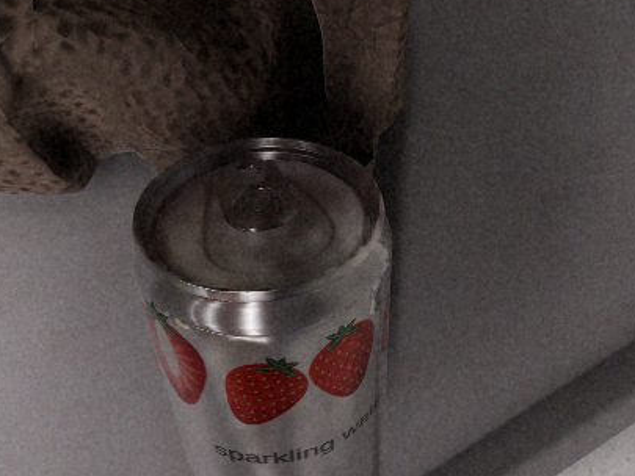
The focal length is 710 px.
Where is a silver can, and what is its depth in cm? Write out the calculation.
Position in the image: (295, 457)
Edge pixels: (152, 342), (388, 342)
Apparent span = 388 - 152 = 236 px
Physical span ≈ 5.3 cm
Depth = focal length · physical span / apparent span = 710 · 5.3 / 236 = 15.9 cm
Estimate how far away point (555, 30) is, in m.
0.24
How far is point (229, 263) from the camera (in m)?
0.14
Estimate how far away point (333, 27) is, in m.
0.16
